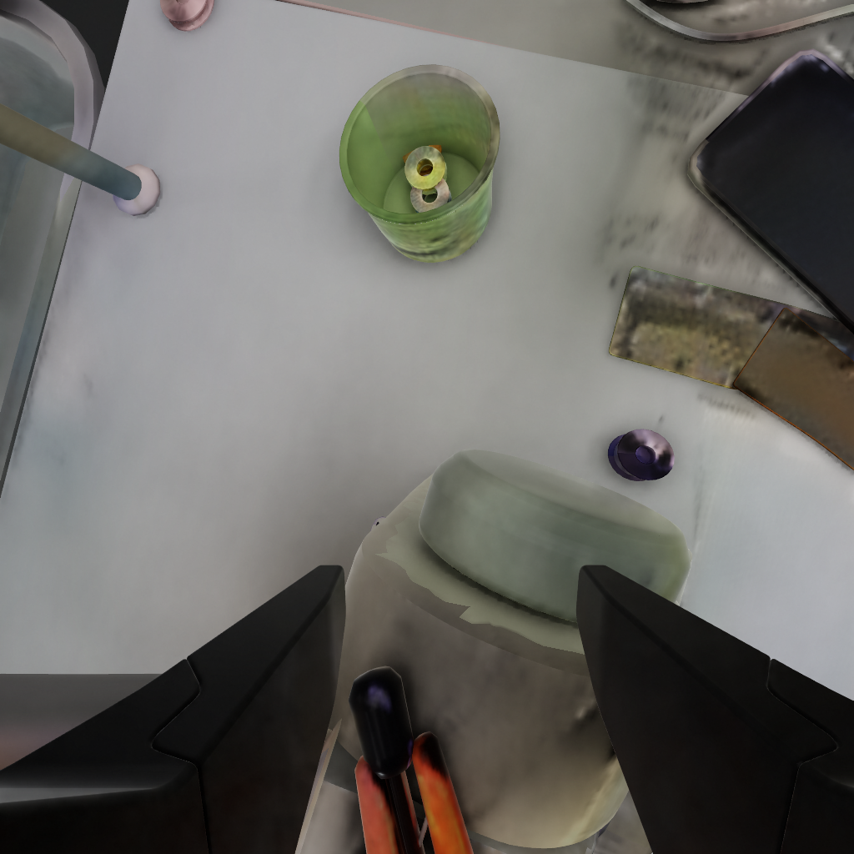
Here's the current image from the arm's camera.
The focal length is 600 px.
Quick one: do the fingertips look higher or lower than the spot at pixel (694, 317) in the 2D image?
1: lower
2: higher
1
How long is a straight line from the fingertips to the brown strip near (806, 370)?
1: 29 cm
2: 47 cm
1
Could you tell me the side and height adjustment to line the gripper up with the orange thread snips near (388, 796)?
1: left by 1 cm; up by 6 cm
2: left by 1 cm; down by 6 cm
2
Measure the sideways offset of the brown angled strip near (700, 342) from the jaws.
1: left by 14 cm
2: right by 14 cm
2
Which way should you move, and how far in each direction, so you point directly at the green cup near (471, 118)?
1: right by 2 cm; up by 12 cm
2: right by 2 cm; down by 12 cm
1
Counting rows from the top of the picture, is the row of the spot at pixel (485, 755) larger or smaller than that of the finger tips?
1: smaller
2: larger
2
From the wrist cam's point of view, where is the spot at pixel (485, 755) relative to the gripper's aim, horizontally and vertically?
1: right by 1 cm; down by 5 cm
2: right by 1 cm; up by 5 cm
1
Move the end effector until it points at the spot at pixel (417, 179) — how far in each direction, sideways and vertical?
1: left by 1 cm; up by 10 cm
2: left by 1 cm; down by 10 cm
1
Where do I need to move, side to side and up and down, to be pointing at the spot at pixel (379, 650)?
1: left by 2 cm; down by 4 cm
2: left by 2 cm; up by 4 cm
1
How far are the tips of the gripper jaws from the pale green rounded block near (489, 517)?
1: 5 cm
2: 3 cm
1
